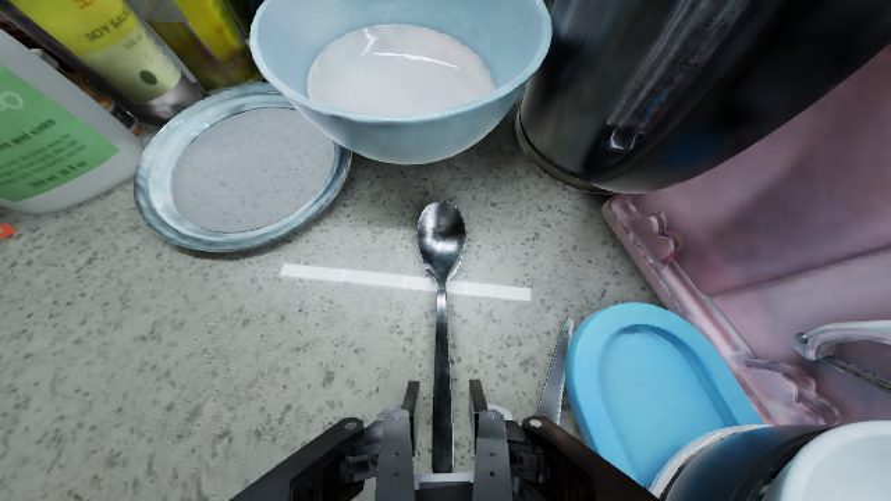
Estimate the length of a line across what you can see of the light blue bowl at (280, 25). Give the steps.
True span: about 16.1 cm
Opposite edges: (267, 82), (527, 82)
Span in the image = 527 - 267 = 260 px
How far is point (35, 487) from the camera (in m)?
0.161
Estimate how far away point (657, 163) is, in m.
0.134
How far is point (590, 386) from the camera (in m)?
0.168
